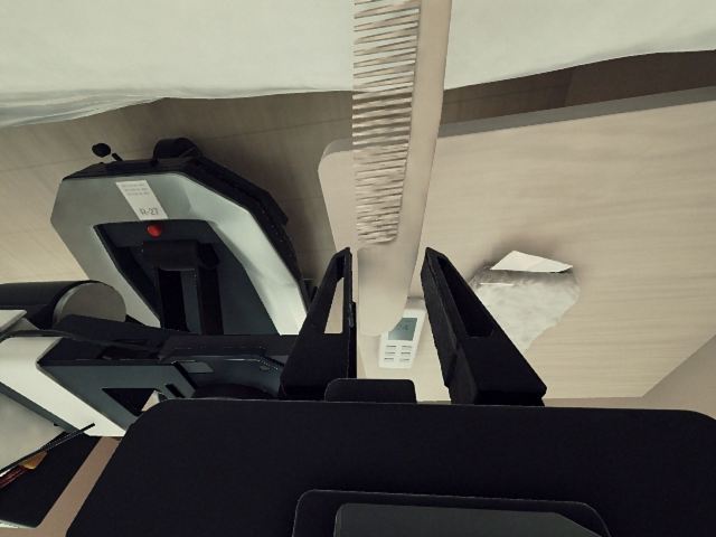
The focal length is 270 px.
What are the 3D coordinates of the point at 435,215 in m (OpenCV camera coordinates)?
(0.073, -0.050, 0.259)

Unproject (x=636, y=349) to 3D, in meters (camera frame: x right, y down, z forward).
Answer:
(0.392, 0.114, 0.386)

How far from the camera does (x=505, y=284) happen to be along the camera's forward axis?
27.2cm

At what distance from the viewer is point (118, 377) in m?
0.239

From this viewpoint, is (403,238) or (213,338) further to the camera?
(213,338)

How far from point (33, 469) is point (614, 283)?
683 millimetres

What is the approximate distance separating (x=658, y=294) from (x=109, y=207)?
0.873 meters

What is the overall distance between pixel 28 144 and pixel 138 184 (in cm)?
55.0

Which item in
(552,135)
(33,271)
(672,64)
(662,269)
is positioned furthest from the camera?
(33,271)

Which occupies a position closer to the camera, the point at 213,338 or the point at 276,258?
the point at 213,338

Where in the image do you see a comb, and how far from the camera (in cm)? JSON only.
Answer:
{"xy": [379, 270], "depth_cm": 12.5}

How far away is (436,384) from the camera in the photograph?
0.477 meters

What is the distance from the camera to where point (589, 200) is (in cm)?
24.3

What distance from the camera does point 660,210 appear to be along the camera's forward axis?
247 millimetres

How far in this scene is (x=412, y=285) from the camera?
0.322 m

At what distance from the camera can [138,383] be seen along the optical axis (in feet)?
0.800

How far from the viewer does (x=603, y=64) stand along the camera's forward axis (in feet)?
1.639

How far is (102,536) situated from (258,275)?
633mm
